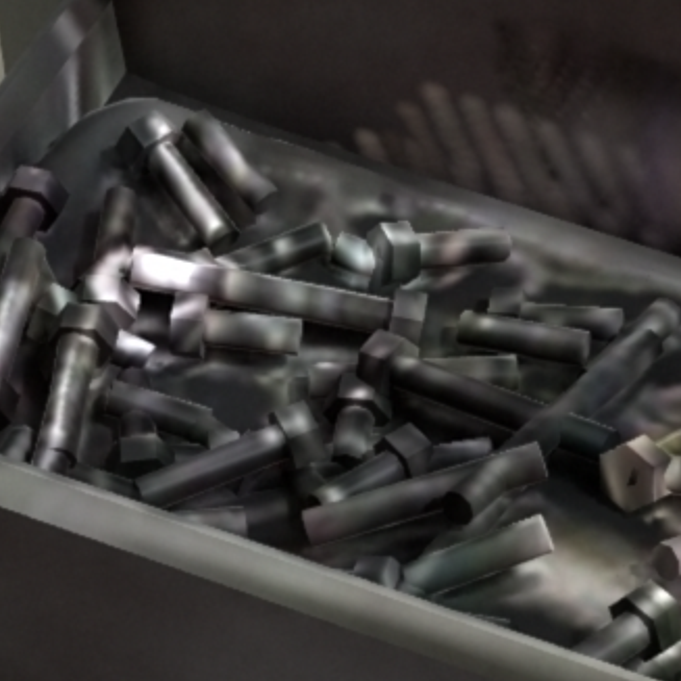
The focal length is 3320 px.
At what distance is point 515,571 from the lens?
349 mm

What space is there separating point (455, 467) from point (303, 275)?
0.141 ft

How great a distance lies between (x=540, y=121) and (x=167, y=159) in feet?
0.144

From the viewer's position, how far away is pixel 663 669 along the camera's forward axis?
339 mm

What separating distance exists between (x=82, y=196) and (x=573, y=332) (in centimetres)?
6.1

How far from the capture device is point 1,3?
98.6 centimetres

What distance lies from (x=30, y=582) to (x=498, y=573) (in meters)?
0.052

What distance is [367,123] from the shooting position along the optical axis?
0.401 meters

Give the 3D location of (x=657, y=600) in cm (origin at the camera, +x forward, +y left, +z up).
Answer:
(33.3, -3.2, -2.6)

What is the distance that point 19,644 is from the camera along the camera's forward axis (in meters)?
0.337

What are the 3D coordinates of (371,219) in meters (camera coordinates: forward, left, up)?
(0.393, -0.004, 0.014)

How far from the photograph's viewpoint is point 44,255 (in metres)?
0.377

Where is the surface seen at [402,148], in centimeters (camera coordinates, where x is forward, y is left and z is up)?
(40.1, -0.8, 2.3)

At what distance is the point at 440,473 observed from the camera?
352mm

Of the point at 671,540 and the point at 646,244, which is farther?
the point at 646,244

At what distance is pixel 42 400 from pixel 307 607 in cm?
7.8

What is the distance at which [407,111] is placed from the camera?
396mm

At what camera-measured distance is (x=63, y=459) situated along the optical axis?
14.10 inches

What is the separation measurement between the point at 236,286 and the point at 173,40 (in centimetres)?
4.5
